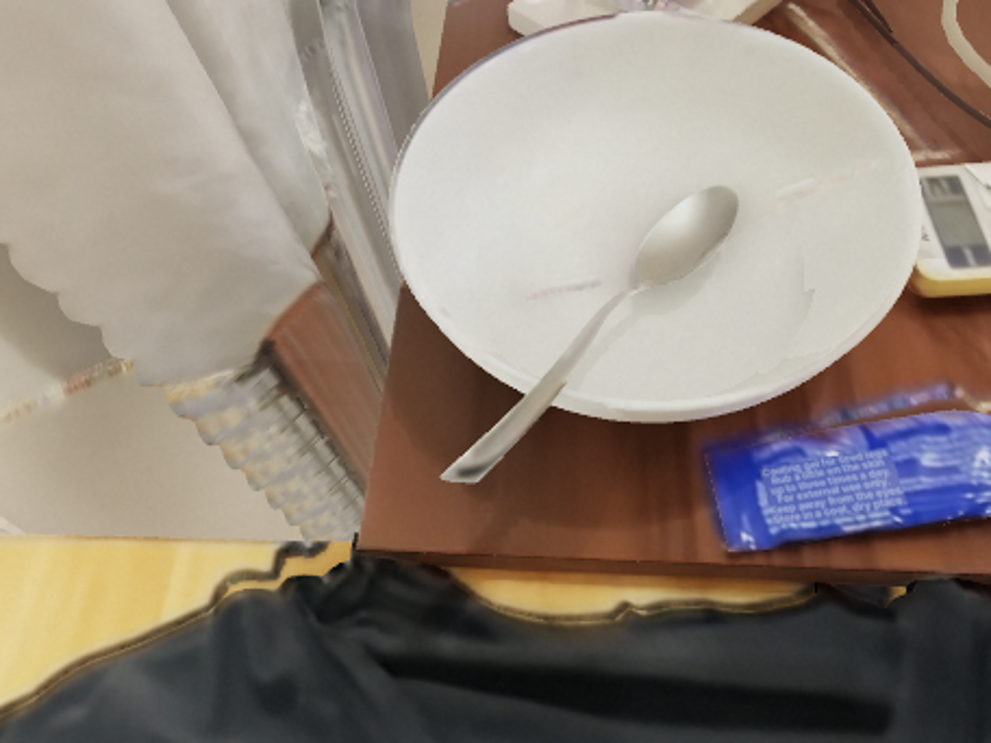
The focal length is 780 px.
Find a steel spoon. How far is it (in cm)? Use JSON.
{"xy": [679, 244], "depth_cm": 31.4}
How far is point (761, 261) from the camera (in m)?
0.305
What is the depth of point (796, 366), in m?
0.249
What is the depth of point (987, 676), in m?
0.248
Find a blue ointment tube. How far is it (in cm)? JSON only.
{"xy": [959, 485], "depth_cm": 25.3}
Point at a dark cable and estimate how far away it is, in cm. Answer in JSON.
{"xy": [879, 24], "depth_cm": 37.5}
